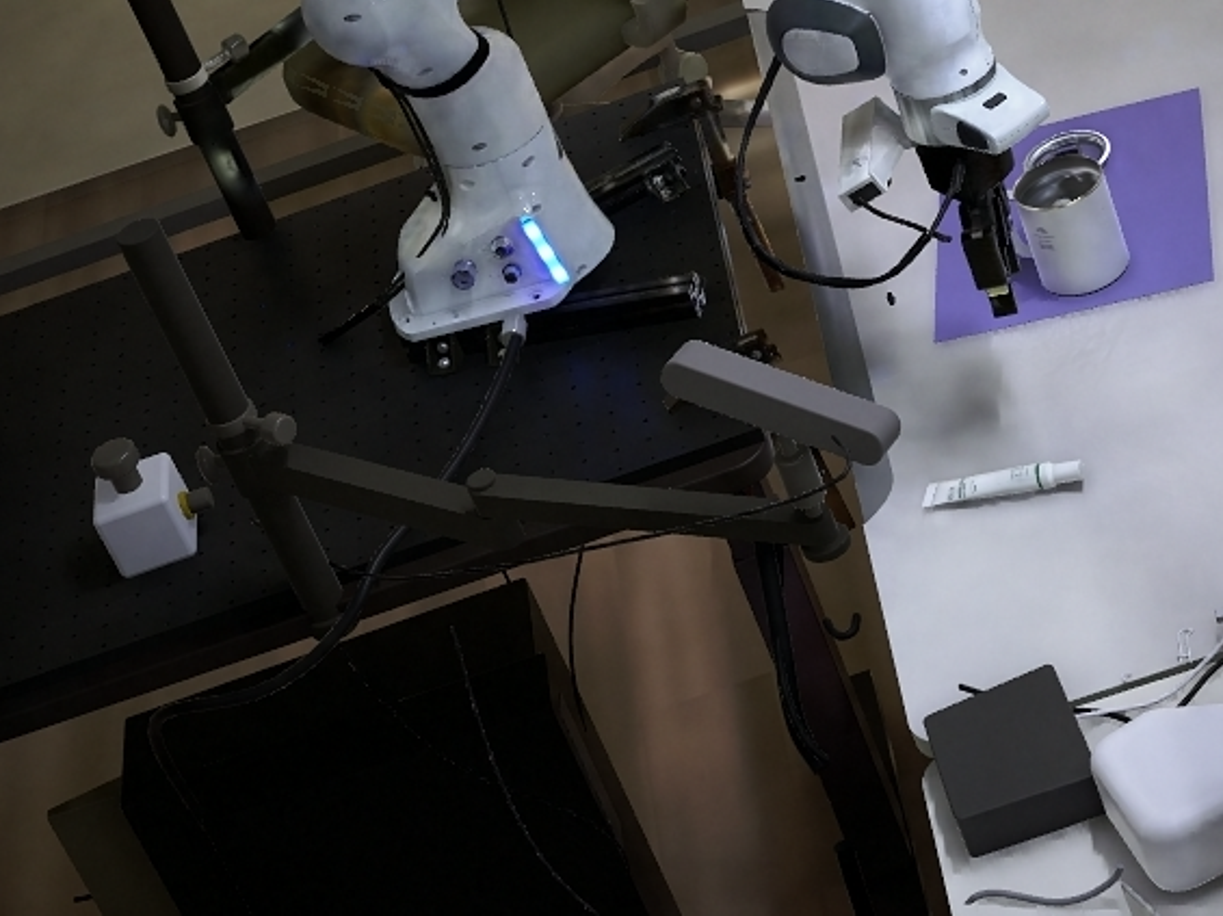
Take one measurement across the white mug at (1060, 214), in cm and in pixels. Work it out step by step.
Real size ≈ 12.9 cm
Endpoints: (1043, 160), (1085, 294)
Apparent size = √((1085 − 1043)² + (294 − 160)²) = 140 px
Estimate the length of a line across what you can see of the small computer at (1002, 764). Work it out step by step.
Real size ≈ 11.3 cm
Endpoints: (943, 786), (1084, 736)
Apparent size = √((1084 − 943)² + (786 − 736)²) = 150 px
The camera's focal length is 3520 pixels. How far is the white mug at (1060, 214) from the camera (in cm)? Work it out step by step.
Distance from the camera = focal length × real size ÷ apparent size = 3520 × 12.9 ÷ 140 = 324.3 cm
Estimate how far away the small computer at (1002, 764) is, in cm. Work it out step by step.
Distance from the camera = focal length × real size ÷ apparent size = 3520 × 11.3 ÷ 150 = 265.2 cm
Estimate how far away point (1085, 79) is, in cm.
350.6
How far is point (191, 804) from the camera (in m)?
3.323
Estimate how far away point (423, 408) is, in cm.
322.1
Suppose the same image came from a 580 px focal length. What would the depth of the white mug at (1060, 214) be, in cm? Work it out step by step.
Distance from the camera = focal length × real size ÷ apparent size = 580 × 12.9 ÷ 140 = 53.4 cm
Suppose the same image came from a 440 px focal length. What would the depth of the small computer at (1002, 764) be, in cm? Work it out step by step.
Distance from the camera = focal length × real size ÷ apparent size = 440 × 11.3 ÷ 150 = 33.1 cm
